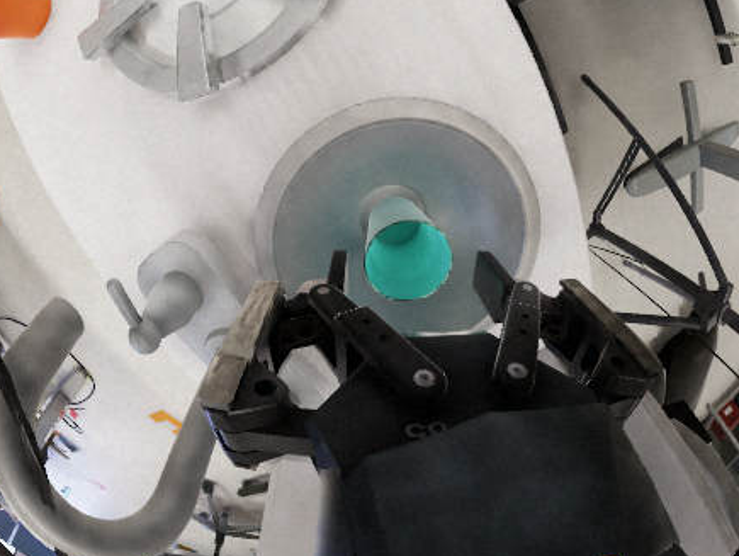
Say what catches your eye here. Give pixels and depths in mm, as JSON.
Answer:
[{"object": "faucet handle", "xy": [179, 289], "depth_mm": 150}, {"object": "teal cup", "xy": [389, 257], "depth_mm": 223}, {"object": "faucet spout", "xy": [191, 453], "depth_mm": 114}]

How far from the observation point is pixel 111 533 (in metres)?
0.059

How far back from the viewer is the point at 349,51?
0.416 feet

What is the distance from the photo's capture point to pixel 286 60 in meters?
0.127

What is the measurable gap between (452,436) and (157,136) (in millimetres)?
187

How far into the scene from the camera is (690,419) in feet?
2.384

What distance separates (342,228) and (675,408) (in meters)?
1.435

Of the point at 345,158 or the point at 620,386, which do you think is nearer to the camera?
the point at 620,386

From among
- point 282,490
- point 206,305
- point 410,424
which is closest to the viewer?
point 410,424

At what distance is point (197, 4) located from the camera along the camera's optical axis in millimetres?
90

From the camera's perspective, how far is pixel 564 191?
163 millimetres

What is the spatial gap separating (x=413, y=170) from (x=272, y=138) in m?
0.101

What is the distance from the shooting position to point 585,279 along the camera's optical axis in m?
0.194

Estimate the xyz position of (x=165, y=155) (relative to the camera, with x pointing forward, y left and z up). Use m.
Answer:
(0.144, 0.110, 0.066)

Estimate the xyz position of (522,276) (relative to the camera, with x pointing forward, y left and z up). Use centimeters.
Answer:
(18.5, -9.4, 0.1)

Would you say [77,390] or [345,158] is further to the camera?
[77,390]

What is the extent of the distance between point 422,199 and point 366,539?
214mm

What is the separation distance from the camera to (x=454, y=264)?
9.09 inches
